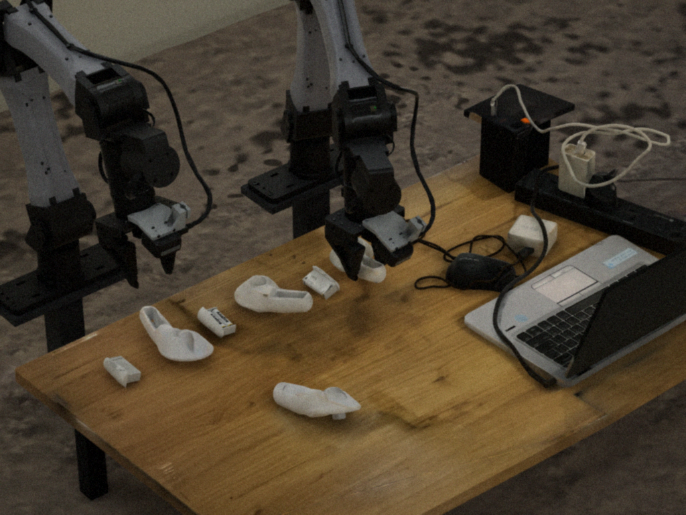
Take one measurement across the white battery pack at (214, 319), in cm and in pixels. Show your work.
True size ≈ 5.6 cm
Edge pixels: (201, 307), (229, 333)
Size in pixels = √((229 − 201)² + (333 − 307)²) = 38 px
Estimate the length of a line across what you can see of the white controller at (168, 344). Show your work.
True size ≈ 4.6 cm
Edge pixels: (162, 355), (178, 328)
Size in pixels = √((178 − 162)² + (355 − 328)²) = 31 px
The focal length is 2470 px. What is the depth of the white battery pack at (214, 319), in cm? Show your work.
Distance = focal length × true size ÷ size in pixels = 2470 × 5.6 ÷ 38 = 364.0 cm
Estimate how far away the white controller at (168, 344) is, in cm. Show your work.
Distance = focal length × true size ÷ size in pixels = 2470 × 4.6 ÷ 31 = 366.5 cm
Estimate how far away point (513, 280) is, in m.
3.567
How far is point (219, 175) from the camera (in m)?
4.223
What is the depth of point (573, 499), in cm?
351.2
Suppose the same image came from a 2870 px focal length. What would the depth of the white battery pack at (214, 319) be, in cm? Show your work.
Distance = focal length × true size ÷ size in pixels = 2870 × 5.6 ÷ 38 = 422.9 cm
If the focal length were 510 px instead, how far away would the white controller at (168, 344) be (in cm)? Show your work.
Distance = focal length × true size ÷ size in pixels = 510 × 4.6 ÷ 31 = 75.7 cm
